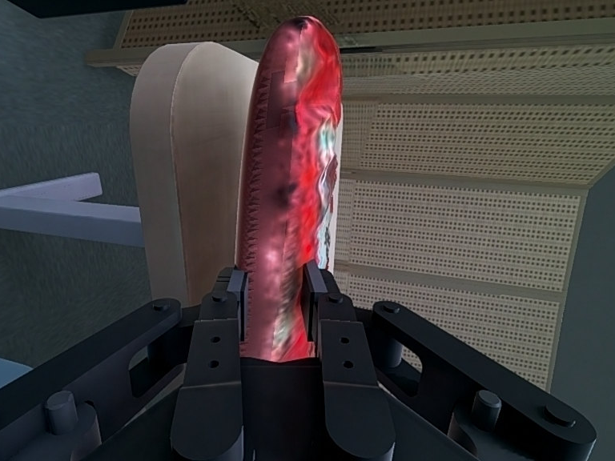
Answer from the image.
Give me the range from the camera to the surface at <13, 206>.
From the lens, the surface at <13, 206> is about 59.0 centimeters away.
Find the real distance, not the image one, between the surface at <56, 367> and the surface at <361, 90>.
The straight-line distance between the surface at <56, 367> and the surface at <361, 90> is 117.6 centimeters.
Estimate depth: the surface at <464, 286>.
The surface at <464, 286> sits 158.7 centimeters from the camera.
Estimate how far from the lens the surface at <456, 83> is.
Looking through the camera, the surface at <456, 83> is about 96.7 centimeters away.
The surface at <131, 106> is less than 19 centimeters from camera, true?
Yes
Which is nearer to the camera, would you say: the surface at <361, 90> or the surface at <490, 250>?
When the surface at <361, 90> and the surface at <490, 250> are compared by distance to the camera, the closer is the surface at <361, 90>.
